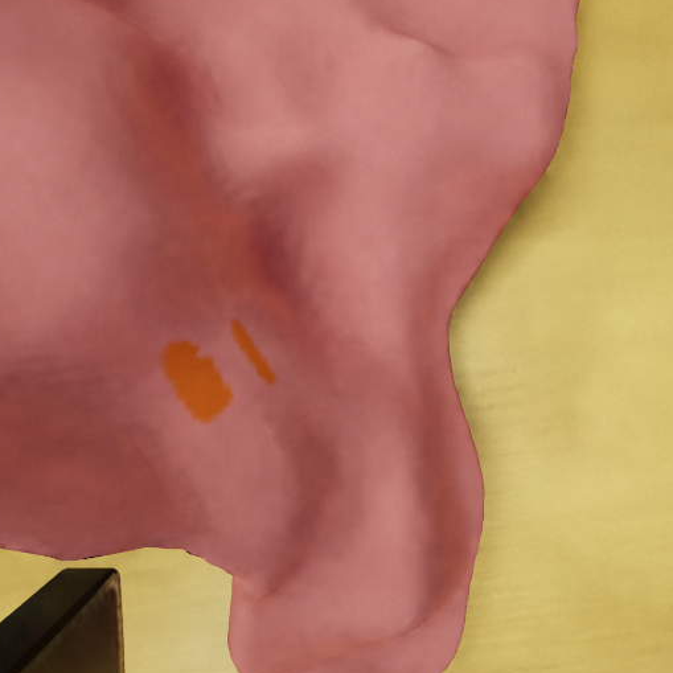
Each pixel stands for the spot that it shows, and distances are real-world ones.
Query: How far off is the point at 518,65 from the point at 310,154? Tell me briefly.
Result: Roughly 5.2 centimeters in a straight line.
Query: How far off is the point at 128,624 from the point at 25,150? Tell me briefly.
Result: Roughly 12.9 centimeters in a straight line.
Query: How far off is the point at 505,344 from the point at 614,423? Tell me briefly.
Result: Roughly 3.9 centimeters in a straight line.
